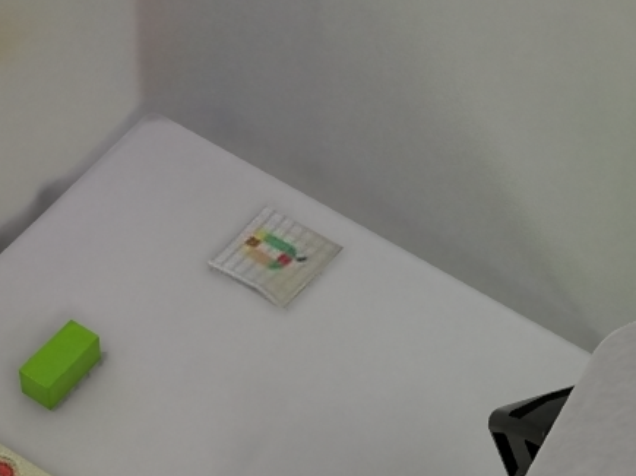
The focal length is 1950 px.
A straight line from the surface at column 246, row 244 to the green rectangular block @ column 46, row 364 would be 21 cm long.
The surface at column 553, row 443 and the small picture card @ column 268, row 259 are 95 cm apart.
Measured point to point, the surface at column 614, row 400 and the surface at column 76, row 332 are 90 cm apart.
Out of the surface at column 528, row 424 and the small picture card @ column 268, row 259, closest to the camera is the surface at column 528, row 424.
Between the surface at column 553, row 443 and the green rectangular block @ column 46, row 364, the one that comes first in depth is the surface at column 553, row 443.
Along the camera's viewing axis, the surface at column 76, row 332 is 151 cm out.
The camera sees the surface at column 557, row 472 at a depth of 63 cm.
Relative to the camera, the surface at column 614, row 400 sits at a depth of 65 cm.
